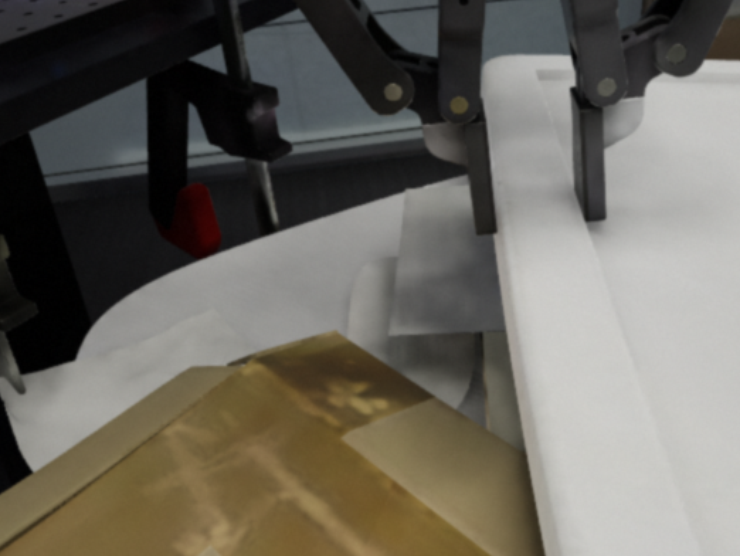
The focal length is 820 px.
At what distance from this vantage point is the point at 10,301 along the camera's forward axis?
0.373m

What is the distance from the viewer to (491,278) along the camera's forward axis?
389 mm

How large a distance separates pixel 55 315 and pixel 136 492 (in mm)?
347

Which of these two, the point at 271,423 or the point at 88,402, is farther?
the point at 88,402

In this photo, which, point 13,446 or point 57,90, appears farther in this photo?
point 13,446

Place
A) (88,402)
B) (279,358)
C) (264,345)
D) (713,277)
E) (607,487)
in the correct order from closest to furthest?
(607,487) < (713,277) < (279,358) < (88,402) < (264,345)

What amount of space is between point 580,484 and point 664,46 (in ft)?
0.416

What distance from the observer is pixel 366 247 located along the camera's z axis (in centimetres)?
51.2

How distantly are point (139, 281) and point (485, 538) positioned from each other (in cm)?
182.4

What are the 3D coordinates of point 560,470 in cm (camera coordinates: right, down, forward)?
(3.8, 3.8, 16.0)

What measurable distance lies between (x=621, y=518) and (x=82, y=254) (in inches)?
82.76

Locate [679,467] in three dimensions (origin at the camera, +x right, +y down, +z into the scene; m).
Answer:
(0.064, 0.039, 0.167)

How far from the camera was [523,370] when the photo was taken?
0.627 ft

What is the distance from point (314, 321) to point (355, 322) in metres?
0.029

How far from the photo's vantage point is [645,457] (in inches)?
6.41

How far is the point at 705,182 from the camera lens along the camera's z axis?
28.5 cm

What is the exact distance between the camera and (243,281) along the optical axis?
490 mm

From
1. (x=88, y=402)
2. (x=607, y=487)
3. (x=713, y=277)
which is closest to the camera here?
(x=607, y=487)

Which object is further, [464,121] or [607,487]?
[464,121]

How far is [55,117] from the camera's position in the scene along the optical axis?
405 mm

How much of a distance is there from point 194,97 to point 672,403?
40.4cm

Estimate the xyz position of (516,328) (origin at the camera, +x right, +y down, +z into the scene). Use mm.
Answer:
(37, 13, 206)

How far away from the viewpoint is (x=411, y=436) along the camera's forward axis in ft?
0.893
